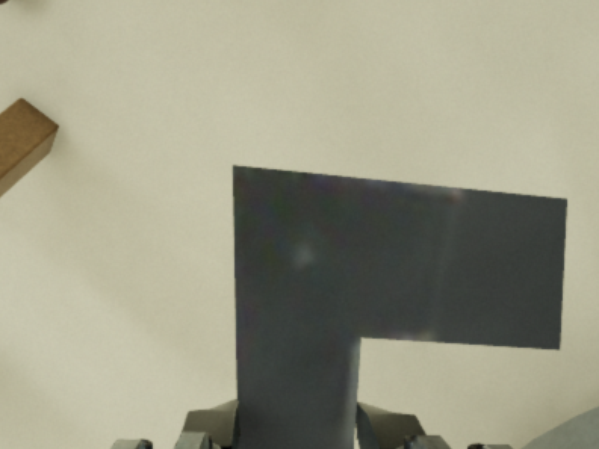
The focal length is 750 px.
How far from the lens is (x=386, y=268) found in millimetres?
222

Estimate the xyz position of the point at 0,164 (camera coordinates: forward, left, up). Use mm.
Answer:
(497, 203, 41)

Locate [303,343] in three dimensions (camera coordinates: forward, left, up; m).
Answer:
(0.222, -0.001, -0.035)

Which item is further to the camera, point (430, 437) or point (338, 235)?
point (338, 235)

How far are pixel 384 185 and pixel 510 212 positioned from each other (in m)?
0.04

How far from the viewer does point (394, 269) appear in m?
0.22

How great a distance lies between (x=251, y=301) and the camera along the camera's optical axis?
221 millimetres

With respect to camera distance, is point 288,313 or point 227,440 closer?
point 227,440

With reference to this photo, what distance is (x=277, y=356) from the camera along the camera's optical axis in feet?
0.73

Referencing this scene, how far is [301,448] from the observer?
0.22m

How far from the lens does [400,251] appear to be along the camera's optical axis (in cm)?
22.2

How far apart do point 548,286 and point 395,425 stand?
0.07m

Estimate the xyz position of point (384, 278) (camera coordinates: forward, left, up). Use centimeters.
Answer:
(22.2, -2.5, -1.6)

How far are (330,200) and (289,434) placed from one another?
71mm

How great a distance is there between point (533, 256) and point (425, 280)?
3.2 cm

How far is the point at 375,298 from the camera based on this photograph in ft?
0.73

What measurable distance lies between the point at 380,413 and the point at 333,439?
30 mm

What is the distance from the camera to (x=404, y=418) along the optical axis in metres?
0.20

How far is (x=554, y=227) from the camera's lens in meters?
0.22

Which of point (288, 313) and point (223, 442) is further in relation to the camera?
point (288, 313)

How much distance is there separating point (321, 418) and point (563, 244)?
0.09m
